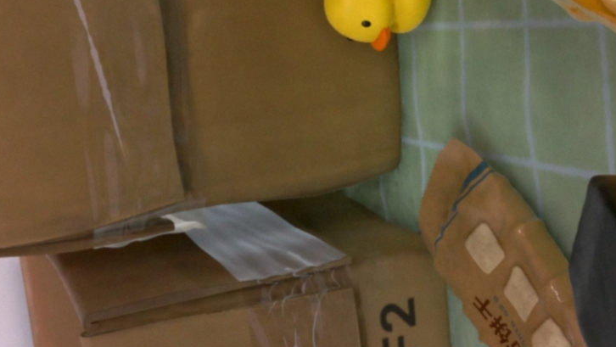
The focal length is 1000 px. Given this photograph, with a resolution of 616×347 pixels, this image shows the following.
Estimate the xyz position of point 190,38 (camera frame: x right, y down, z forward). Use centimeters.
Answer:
(-4.4, -5.1, 37.6)

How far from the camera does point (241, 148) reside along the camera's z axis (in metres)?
0.39

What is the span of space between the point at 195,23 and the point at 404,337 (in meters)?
0.15

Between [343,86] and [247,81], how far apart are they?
0.04 m

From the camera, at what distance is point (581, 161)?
314mm

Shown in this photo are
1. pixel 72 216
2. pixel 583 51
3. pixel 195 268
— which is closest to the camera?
pixel 583 51

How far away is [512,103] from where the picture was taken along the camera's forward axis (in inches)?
13.45

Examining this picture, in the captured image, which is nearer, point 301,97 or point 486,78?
point 486,78

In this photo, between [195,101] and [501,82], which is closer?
[501,82]

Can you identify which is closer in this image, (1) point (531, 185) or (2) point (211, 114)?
(1) point (531, 185)

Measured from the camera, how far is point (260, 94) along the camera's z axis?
0.39 metres

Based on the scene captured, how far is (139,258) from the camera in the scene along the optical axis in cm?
41.5

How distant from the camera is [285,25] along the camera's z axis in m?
0.39

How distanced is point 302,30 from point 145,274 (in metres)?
0.11

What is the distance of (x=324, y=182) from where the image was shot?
410 mm

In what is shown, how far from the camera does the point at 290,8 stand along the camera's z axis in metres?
0.39

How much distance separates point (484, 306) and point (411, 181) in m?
0.08

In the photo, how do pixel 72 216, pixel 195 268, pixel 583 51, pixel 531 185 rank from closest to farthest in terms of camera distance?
1. pixel 583 51
2. pixel 531 185
3. pixel 72 216
4. pixel 195 268

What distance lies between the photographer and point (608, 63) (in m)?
0.29

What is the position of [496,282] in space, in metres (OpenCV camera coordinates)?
(0.065, 0.038, 0.345)

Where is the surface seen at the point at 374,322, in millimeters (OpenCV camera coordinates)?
(27, 59, 398)

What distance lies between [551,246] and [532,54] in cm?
6.3

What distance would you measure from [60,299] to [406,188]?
228 millimetres
